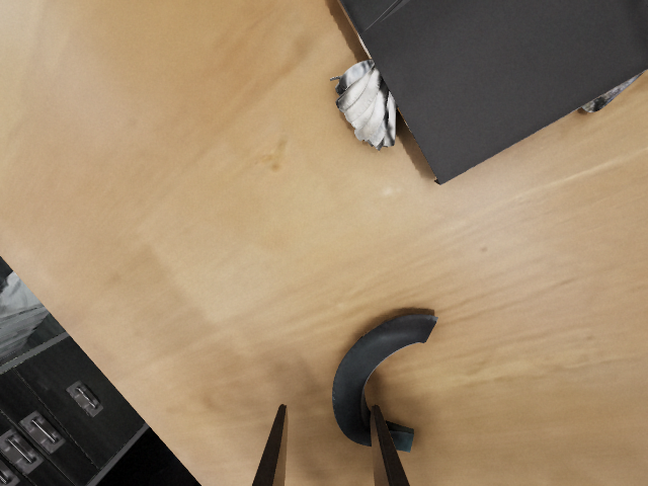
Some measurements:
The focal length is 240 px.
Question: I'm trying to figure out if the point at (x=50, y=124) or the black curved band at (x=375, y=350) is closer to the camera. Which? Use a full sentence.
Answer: For the point at (x=50, y=124) versus the black curved band at (x=375, y=350), closer to the camera is the black curved band at (x=375, y=350).

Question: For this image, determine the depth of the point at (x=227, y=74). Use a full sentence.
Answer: The camera is separated from the point at (x=227, y=74) by 9.4 cm.

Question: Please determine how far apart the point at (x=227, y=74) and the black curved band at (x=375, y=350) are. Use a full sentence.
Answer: The estimated distance from the black curved band at (x=375, y=350) to the point at (x=227, y=74) is 13.0 cm.

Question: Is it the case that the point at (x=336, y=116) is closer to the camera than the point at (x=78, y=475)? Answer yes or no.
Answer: yes

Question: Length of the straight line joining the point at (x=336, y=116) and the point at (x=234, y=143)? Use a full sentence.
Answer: Between the point at (x=336, y=116) and the point at (x=234, y=143), the distance is 4.6 cm.

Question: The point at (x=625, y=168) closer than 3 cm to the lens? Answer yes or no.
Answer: no

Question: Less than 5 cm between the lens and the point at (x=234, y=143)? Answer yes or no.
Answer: no

